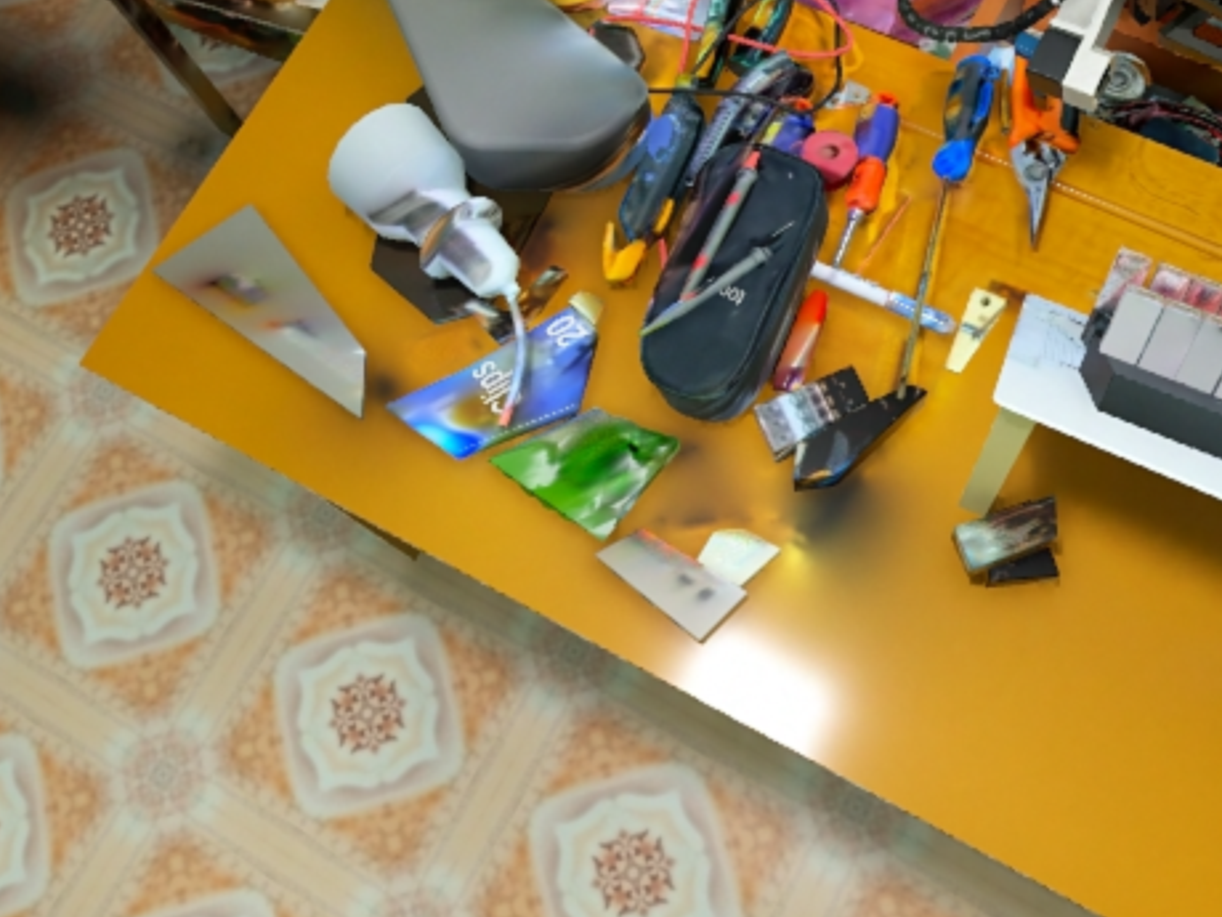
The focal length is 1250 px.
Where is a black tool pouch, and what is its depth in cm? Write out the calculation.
Position in the image: (750, 320)
Endpoints: (684, 414), (780, 150)
Apparent span = √((780 − 684)² + (414 − 150)²) = 281 px
Real span ≈ 20.3 cm
Depth = focal length × real span / apparent span = 1250 × 20.3 / 281 = 90.3 cm
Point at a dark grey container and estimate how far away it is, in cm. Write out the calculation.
Position in the image: (537, 131)
Endpoints: (444, 132), (550, 2)
Apparent span = √((550 − 444)² + (132 − 2)²) = 168 px
Real span ≈ 12.8 cm
Depth = focal length × real span / apparent span = 1250 × 12.8 / 168 = 95.2 cm
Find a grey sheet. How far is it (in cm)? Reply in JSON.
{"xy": [298, 333], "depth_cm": 94.8}
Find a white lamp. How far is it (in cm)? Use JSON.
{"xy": [429, 184], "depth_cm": 89.1}
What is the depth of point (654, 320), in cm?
86.4
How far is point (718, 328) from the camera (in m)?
0.86
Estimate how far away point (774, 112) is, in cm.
95.3
